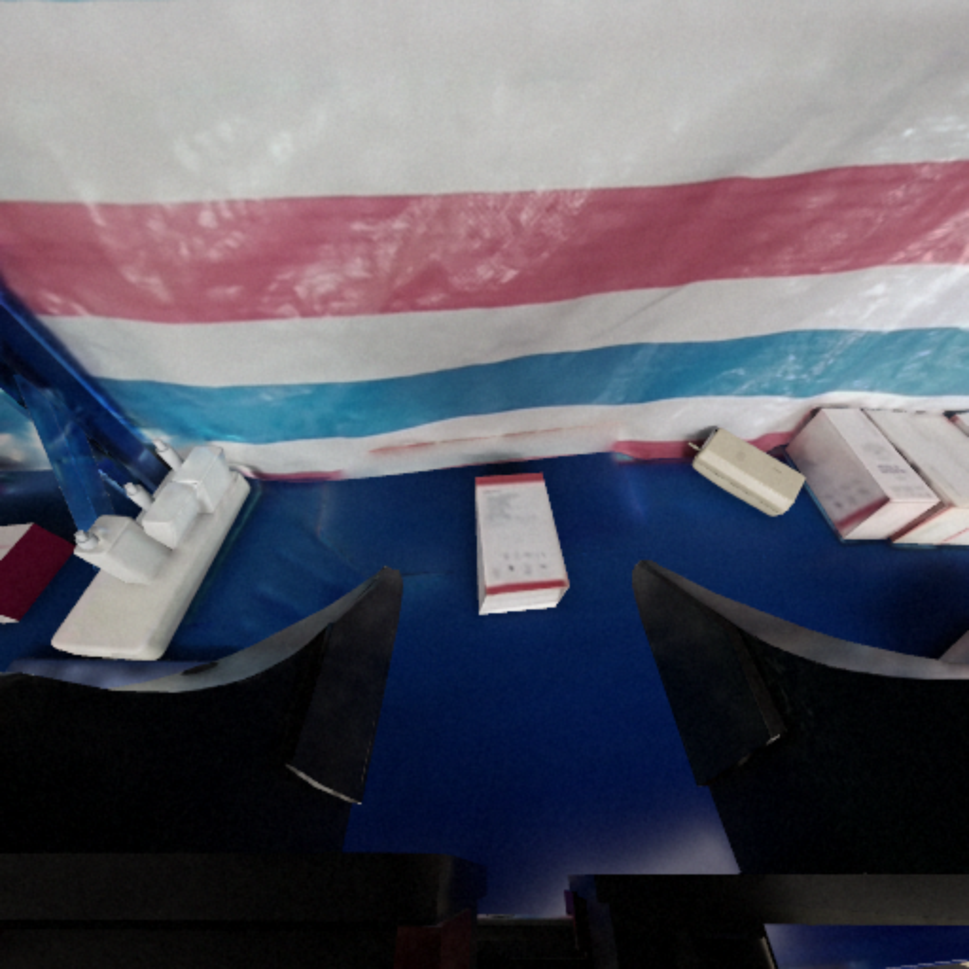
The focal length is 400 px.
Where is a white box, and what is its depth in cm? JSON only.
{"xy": [515, 551], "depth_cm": 35.0}
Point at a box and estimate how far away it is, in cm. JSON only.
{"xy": [924, 460], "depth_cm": 38.9}
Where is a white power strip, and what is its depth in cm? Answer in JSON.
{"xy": [197, 515], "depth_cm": 39.2}
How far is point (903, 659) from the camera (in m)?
0.062
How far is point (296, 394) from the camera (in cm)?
35.1
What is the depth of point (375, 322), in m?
0.303
